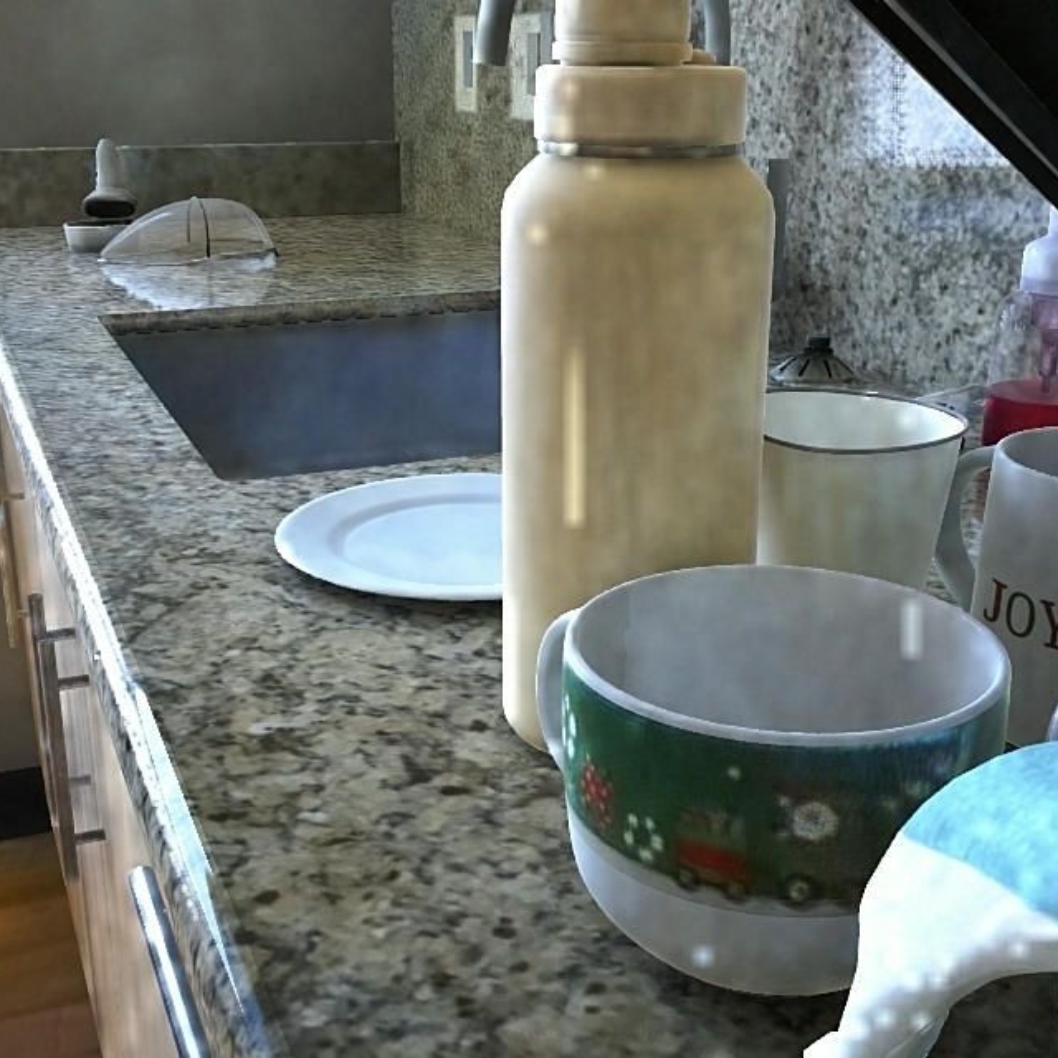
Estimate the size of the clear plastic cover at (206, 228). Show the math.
Actual size ≈ 16.4 cm
Opposite edges: (112, 239), (262, 223)
Apparent size = sqrt((262 - 112)^2 + (239 - 223)^2) = 151 px
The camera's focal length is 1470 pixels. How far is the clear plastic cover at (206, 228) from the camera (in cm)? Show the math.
Distance from the camera = focal length * actual size / apparent size = 1470 * 16.4 / 151 = 159.7 cm
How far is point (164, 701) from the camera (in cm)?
56.5
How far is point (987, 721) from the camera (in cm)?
36.2
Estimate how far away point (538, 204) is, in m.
0.463
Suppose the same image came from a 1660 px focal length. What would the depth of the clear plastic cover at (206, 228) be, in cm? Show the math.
Distance from the camera = focal length * actual size / apparent size = 1660 * 16.4 / 151 = 180.3 cm
